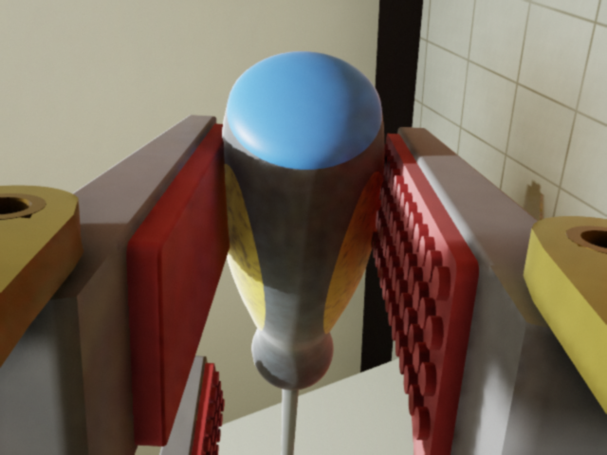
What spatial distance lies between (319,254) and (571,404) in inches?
2.23

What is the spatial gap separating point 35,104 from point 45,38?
0.549 ft

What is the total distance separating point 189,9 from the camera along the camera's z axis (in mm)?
1643

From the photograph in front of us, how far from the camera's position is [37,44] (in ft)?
5.03

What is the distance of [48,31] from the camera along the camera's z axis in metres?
1.53

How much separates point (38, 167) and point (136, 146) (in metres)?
0.26

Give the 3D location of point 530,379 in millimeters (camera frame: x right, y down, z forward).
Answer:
(16, 11, 45)

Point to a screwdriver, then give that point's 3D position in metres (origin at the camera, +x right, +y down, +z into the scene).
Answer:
[303,159], at (0.000, -0.009, 0.085)

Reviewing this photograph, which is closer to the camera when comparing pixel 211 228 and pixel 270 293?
pixel 211 228

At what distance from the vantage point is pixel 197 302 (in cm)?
7.9

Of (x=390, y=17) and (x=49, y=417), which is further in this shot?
(x=390, y=17)

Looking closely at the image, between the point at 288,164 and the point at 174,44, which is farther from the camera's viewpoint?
the point at 174,44

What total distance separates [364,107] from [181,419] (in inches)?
3.37

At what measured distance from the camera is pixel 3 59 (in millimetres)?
1519

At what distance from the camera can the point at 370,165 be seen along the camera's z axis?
93 mm

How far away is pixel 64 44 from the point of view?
1.56 meters

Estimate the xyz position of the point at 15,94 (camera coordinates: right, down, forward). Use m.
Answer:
(-0.696, -0.322, 1.570)

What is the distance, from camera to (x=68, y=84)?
63.48 inches
